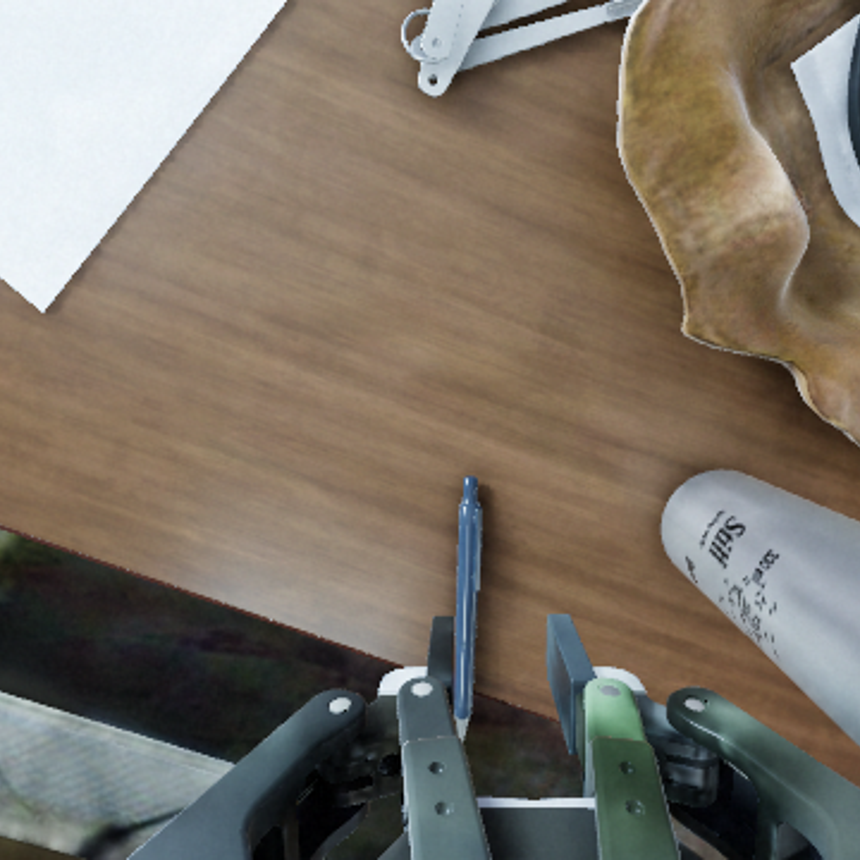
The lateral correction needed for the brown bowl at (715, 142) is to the right.
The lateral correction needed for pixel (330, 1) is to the left.
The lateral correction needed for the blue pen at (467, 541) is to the left.
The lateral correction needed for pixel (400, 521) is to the left.
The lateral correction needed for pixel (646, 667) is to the right.
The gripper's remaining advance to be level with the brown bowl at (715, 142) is 3 cm.
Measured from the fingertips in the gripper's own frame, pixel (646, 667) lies 8 cm right, 7 cm down and 9 cm forward.
